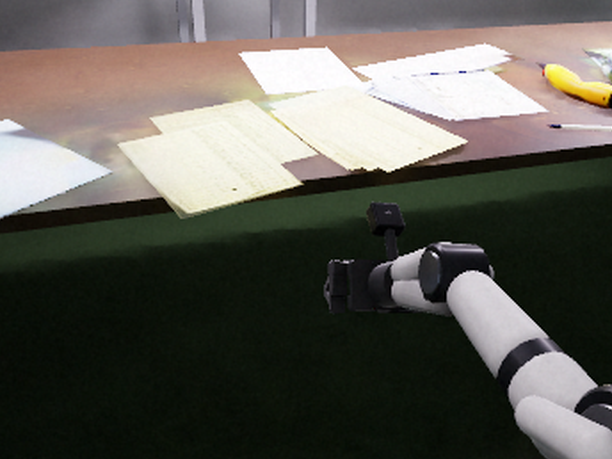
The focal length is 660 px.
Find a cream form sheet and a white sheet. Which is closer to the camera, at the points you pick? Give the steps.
Cream form sheet: pixel (395, 132), depth ≈ 118.2 cm
White sheet: pixel (273, 79), depth ≈ 140.6 cm
Depths: 118.2 < 140.6
Closer: cream form sheet
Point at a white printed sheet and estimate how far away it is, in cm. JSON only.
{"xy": [484, 100], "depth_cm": 135.5}
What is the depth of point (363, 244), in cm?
237.2
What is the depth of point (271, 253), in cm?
229.5
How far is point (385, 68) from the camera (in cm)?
150.3
